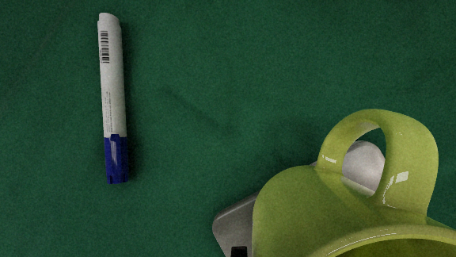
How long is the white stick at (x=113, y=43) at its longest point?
9.1 cm.

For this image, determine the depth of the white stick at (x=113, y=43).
14.2 cm.

